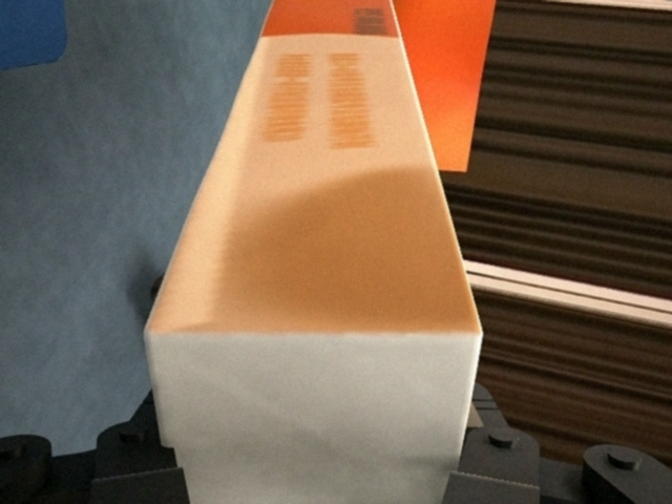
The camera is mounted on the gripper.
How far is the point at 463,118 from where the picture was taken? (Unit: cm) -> Approximately 31.8 cm.
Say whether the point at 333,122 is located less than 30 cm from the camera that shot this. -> Yes.
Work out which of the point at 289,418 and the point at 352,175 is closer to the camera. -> The point at 289,418.
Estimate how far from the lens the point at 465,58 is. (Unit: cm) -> Approximately 30.5 cm.
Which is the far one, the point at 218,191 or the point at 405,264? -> The point at 218,191.
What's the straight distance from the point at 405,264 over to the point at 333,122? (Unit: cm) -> Approximately 6.4 cm.
